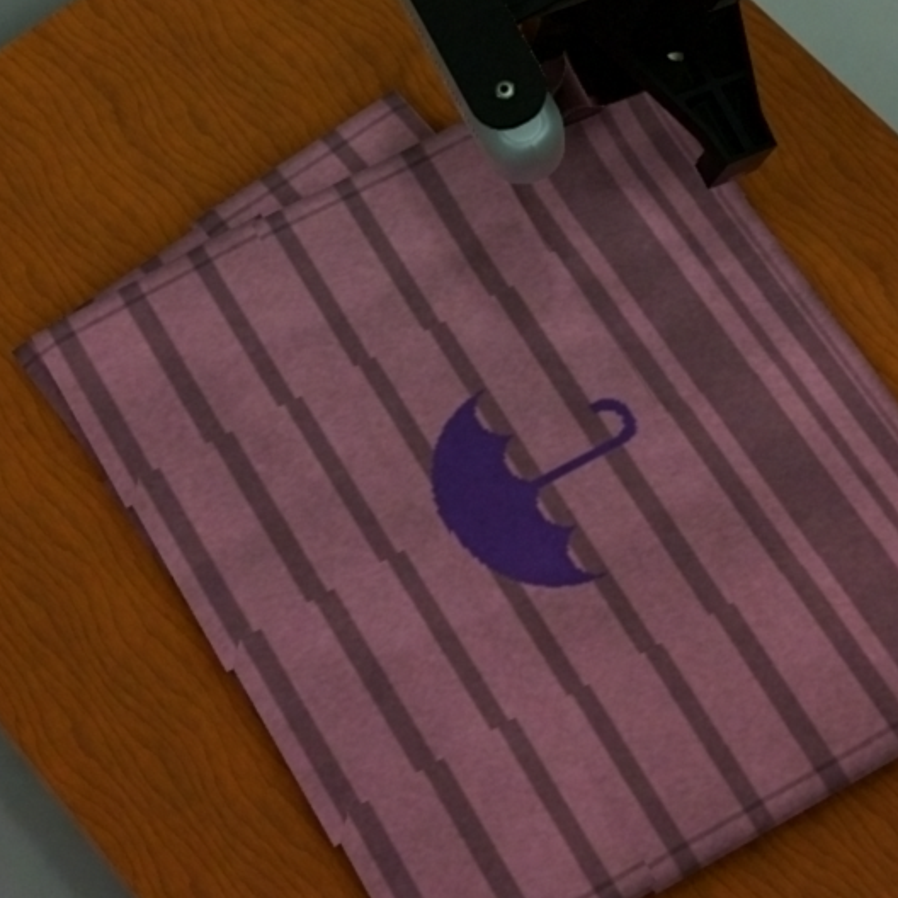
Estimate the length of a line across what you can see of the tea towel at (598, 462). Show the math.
Real size ≈ 22.9 cm
Edges: (242, 690), (831, 313)
Size in pixels = √((831 - 242)² + (690 - 313)²) = 699 px
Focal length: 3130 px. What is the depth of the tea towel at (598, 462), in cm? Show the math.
Depth = focal length · real size / size in pixels = 3130 · 22.9 / 699 = 102.5 cm
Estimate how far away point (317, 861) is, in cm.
94.5
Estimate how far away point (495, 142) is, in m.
0.926
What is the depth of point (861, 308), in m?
1.042
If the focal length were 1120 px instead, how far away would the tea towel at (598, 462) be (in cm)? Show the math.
Depth = focal length · real size / size in pixels = 1120 · 22.9 / 699 = 36.7 cm
